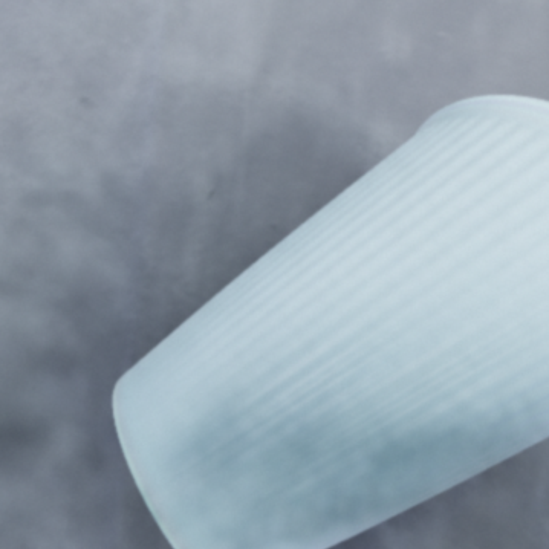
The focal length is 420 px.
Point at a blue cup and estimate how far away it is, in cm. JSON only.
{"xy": [384, 367], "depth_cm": 7.3}
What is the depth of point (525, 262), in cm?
7.2
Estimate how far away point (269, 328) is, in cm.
8.1
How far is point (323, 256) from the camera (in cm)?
8.5
